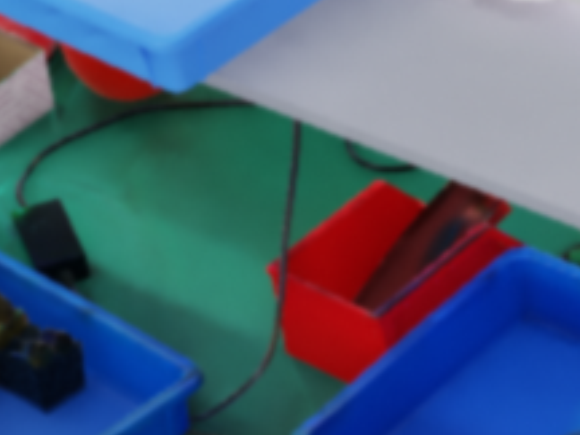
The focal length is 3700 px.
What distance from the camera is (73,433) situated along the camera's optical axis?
3848 millimetres

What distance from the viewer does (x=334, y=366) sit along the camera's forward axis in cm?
386.0

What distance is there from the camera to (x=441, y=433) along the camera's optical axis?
3.77m

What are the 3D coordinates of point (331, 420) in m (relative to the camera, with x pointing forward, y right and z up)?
(3.706, 0.042, -0.203)

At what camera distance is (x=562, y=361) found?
3836 millimetres

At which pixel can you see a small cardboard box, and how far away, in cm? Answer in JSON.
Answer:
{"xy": [22, 103], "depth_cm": 430.4}

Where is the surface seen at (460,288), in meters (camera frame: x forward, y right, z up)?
(3.858, 0.177, -0.074)

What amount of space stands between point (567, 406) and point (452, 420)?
118 mm

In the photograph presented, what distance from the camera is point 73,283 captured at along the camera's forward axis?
13.236 ft

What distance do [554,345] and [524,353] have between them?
0.105 feet

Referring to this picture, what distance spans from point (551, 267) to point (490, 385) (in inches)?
5.52

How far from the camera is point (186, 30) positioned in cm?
342.4

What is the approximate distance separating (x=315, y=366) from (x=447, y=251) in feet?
0.62

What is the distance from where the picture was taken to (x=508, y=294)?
3875mm

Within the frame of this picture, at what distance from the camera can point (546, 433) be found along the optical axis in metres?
3.75
